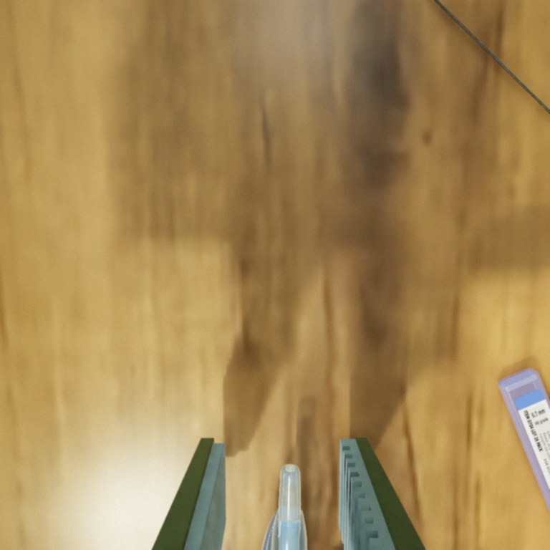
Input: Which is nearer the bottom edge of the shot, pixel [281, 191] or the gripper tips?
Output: The gripper tips
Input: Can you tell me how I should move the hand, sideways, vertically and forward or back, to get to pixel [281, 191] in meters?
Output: Left: 0.001 meters, up: 0.077 meters and forward: 0.015 meters
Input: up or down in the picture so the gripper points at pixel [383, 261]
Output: Up
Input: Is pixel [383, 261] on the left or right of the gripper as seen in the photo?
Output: Right
